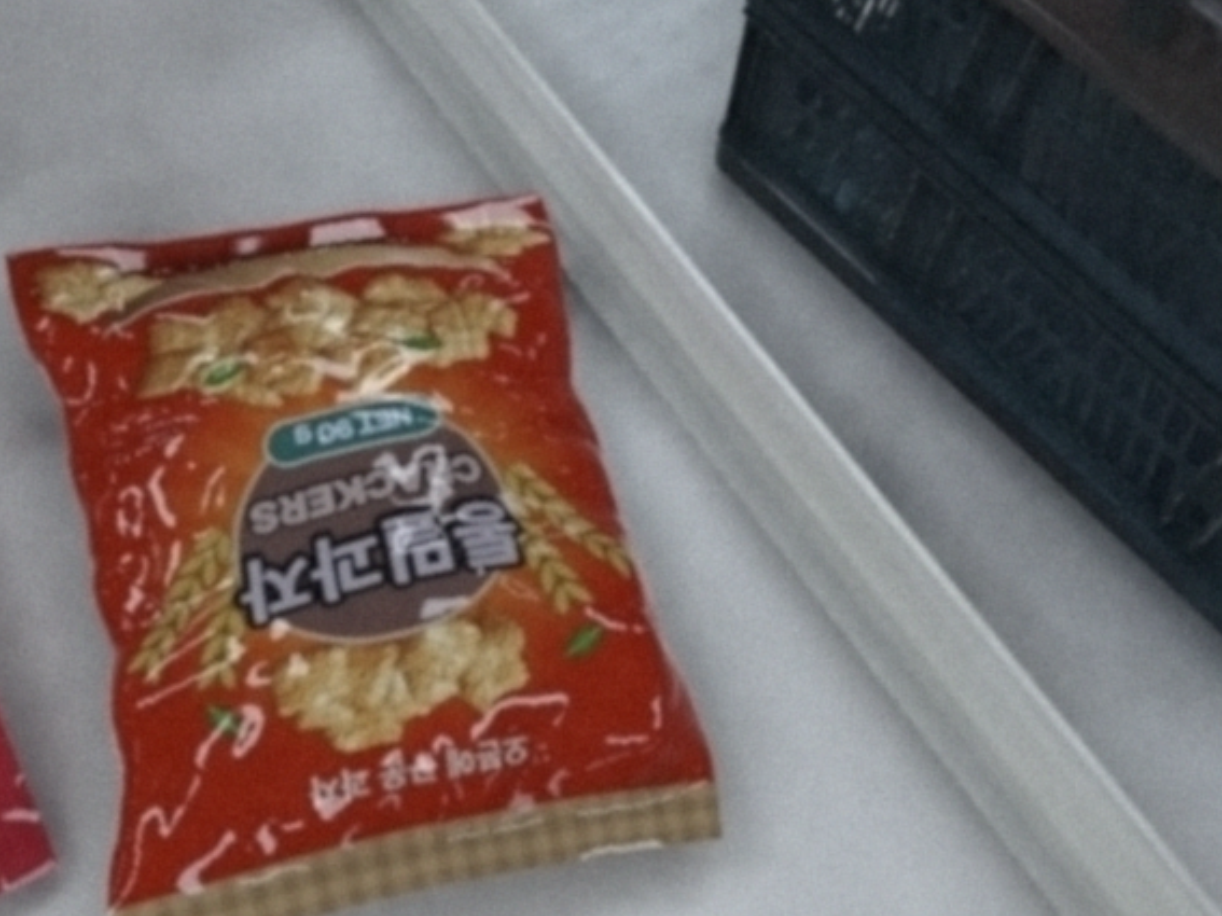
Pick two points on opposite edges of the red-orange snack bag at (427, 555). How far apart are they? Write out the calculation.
Actual size ~ 14.7 cm
Edge pixels: (97, 607), (624, 525)
Size in the image = sqrt((624 - 97)**2 + (607 - 525)**2) = 533 px
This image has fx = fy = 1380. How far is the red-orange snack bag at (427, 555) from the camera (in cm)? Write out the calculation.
Depth = focal length * actual size / size in the image = 1380 * 14.7 / 533 = 38.1 cm
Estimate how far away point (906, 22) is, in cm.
50.4
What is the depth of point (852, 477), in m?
0.391
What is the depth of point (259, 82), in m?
0.500
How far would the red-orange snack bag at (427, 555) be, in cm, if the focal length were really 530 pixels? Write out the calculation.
Depth = focal length * actual size / size in the image = 530 * 14.7 / 533 = 14.6 cm
